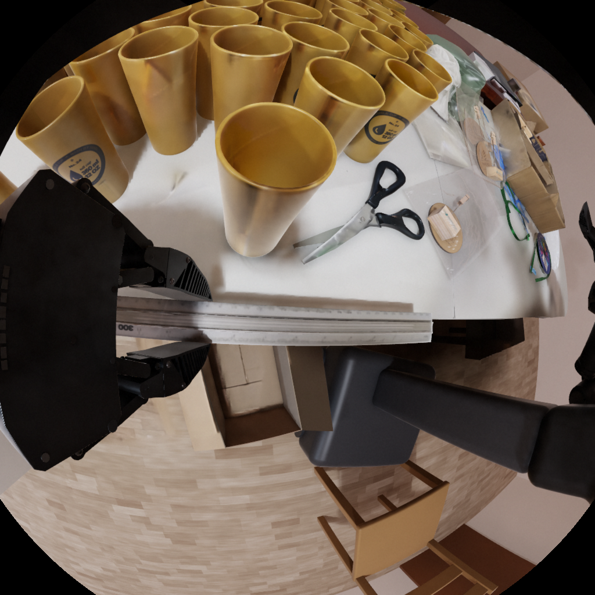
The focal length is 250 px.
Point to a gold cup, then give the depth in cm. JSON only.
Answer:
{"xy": [276, 140], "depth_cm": 14.5}

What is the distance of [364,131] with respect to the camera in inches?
9.08

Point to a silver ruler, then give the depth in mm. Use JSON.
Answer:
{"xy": [153, 316], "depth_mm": 168}

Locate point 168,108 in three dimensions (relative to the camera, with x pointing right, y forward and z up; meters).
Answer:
(-0.113, 0.152, 0.166)

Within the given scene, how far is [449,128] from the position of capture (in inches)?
14.27

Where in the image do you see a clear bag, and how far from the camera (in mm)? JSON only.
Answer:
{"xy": [462, 219], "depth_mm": 290}

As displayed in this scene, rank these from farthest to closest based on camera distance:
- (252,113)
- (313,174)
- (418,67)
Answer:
(418,67) > (313,174) > (252,113)

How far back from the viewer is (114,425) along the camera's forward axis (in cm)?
6.1

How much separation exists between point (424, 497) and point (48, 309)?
104.4 cm

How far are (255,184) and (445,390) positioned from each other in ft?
2.056

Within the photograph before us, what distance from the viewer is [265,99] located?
168mm

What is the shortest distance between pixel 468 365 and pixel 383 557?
47.24 inches

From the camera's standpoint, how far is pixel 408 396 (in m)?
0.618

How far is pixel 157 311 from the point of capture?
169 millimetres

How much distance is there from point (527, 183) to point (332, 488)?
1.202 meters

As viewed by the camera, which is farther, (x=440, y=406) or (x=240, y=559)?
(x=240, y=559)

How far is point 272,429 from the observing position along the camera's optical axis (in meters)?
0.733

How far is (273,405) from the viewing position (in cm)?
92.2

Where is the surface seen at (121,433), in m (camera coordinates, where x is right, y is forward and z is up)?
(-0.728, 0.734, -0.565)

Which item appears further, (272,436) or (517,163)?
(272,436)
